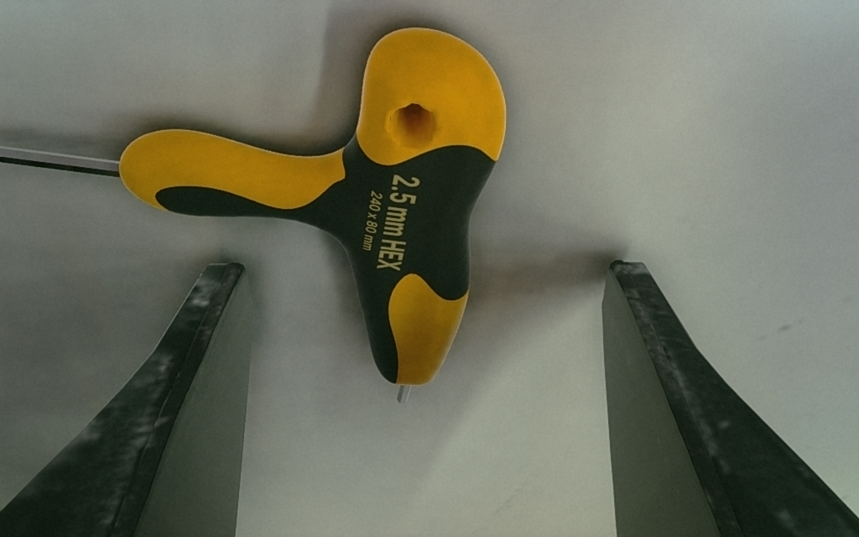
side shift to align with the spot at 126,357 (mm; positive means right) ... -66
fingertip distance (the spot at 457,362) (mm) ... 26
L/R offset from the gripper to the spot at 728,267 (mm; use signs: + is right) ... 60
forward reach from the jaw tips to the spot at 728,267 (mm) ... 5
